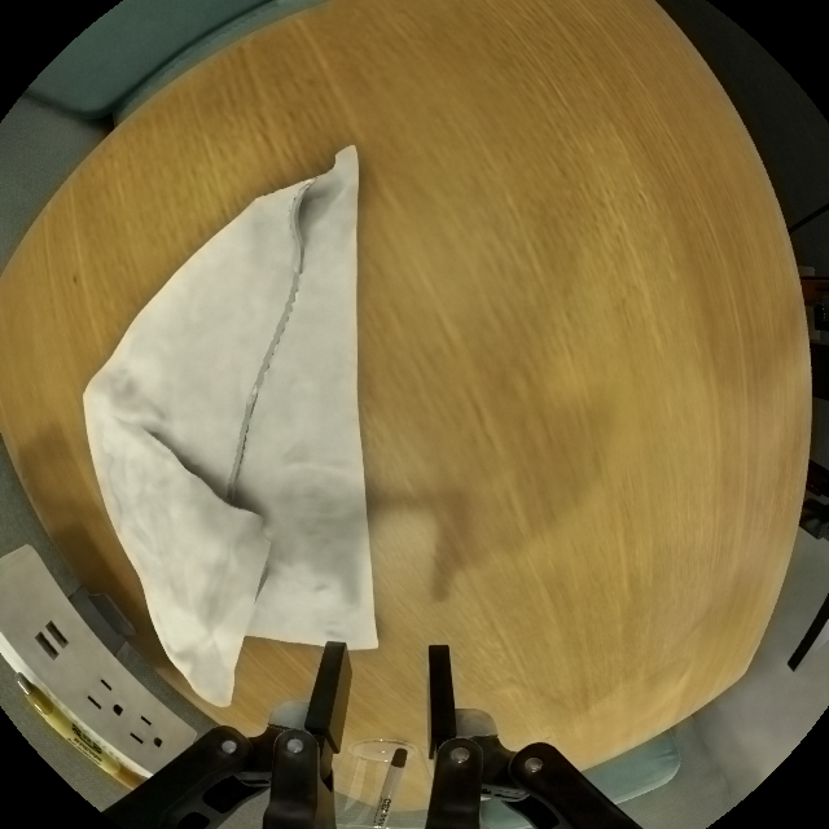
Query: Which is closer, the white cloth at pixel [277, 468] or pixel [628, 220], to the gripper fingertips?
A. pixel [628, 220]
B. the white cloth
Result: B
Query: Where does pixel [80, 356] sit laterally compared with the fingertips?
A. 13.7 cm right
B. 13.7 cm left
Result: B
Query: How far do you have to raise or lower the gripper, in its own frame, to point straight at pixel [80, 356]?
A. 11.0 cm down
B. 11.0 cm up
Result: B
Query: How far apart are the fingertips and pixel [803, 351]?
A. 7.3 cm
B. 26.4 cm
C. 17.2 cm
D. 11.2 cm
Result: B
